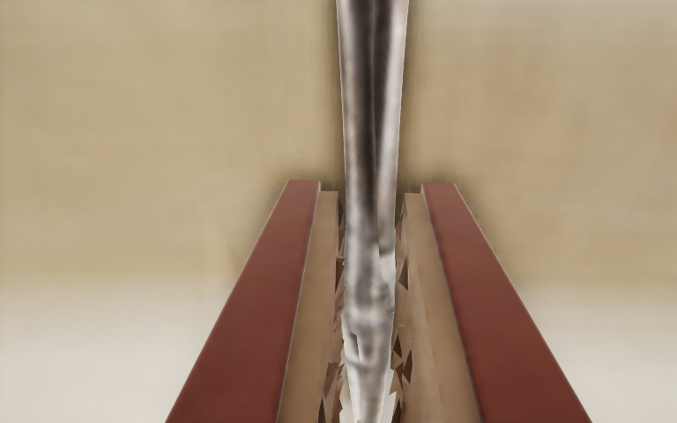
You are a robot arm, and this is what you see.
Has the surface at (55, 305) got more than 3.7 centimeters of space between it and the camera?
yes
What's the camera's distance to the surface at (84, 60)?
Its depth is about 7.1 centimeters.
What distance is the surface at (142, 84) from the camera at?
It's 7.2 centimeters away.
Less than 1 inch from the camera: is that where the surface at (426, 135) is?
no
